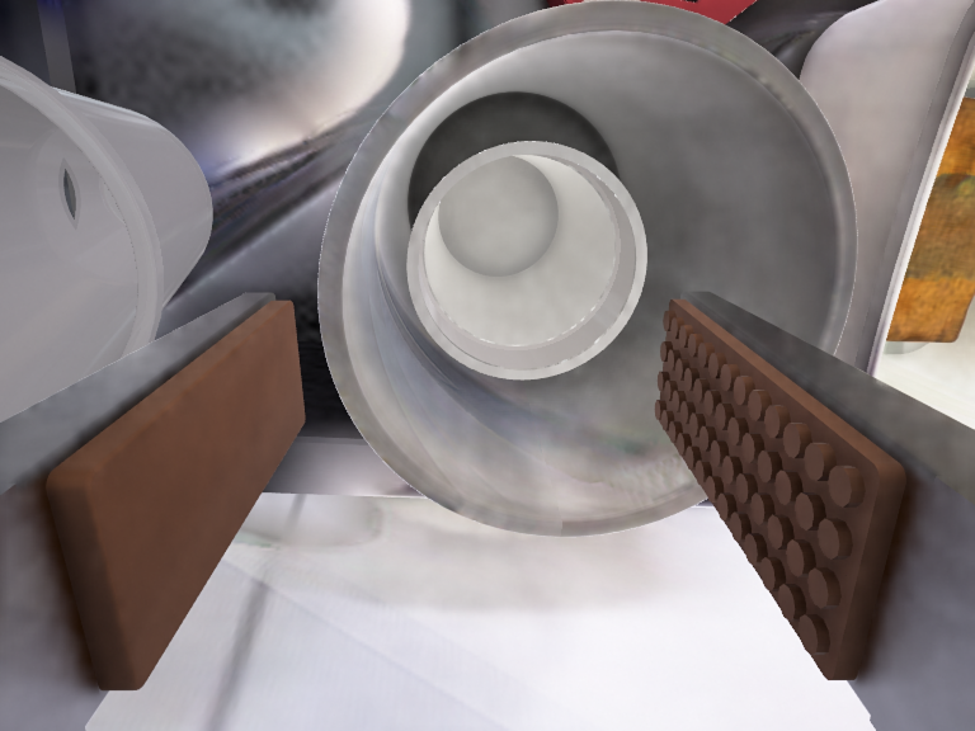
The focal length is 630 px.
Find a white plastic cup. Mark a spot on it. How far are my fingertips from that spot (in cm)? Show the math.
Where the fingertips would meet: pixel (479, 353), depth ≈ 10.2 cm
White plastic cup: pixel (531, 264), depth ≈ 28.1 cm
Ahead = object depth - fingertip depth = 28.1 - 10.2 = 17.9 cm
Right of the fingertips ≈ 2.1 cm
Down from the fingertips ≈ -4.3 cm
Straight-line distance = √(ahead² + right² + down²) = √(17.9² + 2.1² + (-4.3)²) = 18.5 cm
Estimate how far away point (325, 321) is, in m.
0.132
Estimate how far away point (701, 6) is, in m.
0.241
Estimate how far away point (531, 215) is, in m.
0.273
